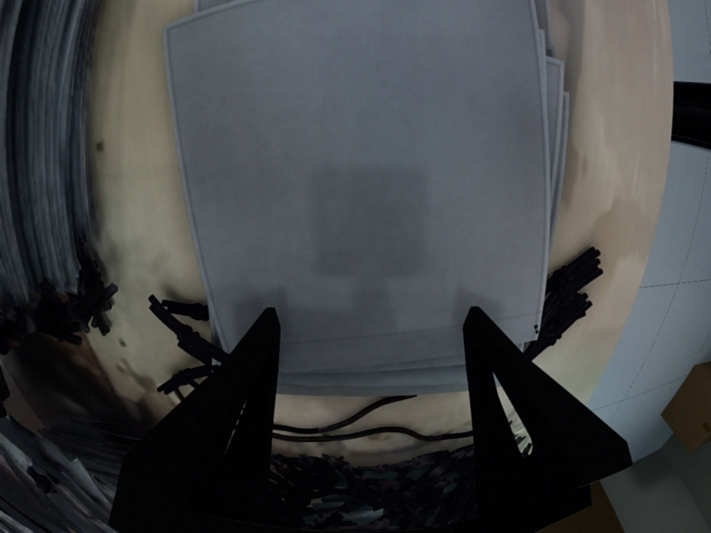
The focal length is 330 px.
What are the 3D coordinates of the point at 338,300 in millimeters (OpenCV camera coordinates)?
(-7, 15, 139)

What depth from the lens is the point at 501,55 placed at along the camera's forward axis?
10.4cm

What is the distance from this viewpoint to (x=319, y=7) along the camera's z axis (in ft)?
0.32

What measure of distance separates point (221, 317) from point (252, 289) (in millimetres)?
23

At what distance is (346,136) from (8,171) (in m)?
0.13

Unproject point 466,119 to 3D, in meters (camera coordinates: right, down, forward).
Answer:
(0.044, -0.058, 0.115)

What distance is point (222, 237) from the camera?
0.13 m

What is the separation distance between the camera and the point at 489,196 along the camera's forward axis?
0.12 metres

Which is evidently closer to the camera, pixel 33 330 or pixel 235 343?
pixel 33 330

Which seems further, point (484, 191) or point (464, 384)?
point (464, 384)

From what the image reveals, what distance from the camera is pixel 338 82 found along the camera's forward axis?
110 mm

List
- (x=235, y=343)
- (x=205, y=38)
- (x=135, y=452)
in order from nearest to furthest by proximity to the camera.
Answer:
(x=135, y=452) < (x=205, y=38) < (x=235, y=343)

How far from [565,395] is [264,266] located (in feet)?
0.39

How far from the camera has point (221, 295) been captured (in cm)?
13.9

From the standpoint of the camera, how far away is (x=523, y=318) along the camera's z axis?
143mm

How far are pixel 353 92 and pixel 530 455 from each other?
5.20 inches

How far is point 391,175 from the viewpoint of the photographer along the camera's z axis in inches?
4.83
